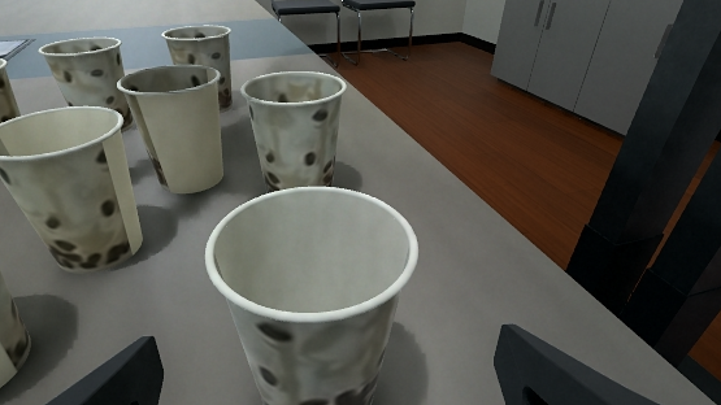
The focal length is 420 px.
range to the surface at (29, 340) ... 209 millimetres
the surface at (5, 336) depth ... 186 millimetres
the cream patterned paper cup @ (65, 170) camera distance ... 216 millimetres
